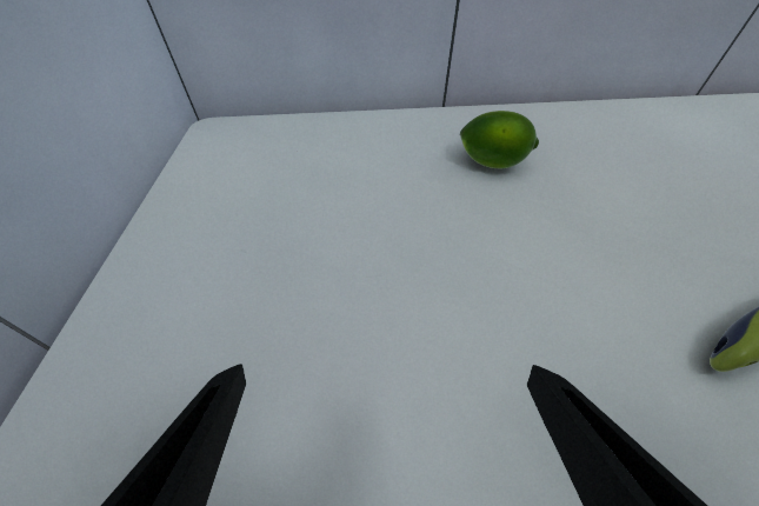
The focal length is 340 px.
[request] Up or down, and how much, to bring the fingers in line with the surface at (x=66, y=180) in the wrist camera picture?
[reply] 0.5 inches up.
[request] Which sits nearest the claw tips: the surface at (x=561, y=350) or the green lime at (x=508, y=147)?
[reply] The surface at (x=561, y=350).
[request] What lateral offset do the fingertips have to make up to be aligned with the surface at (x=66, y=180)?
[reply] 11.3 inches left.
[request] Along the tool's pointing axis, how far past the tip is the surface at (x=66, y=180)?
[reply] ~9.3 inches.
[request] The surface at (x=294, y=274) is to the right of the end effector, true? Reply YES or NO.
[reply] NO.
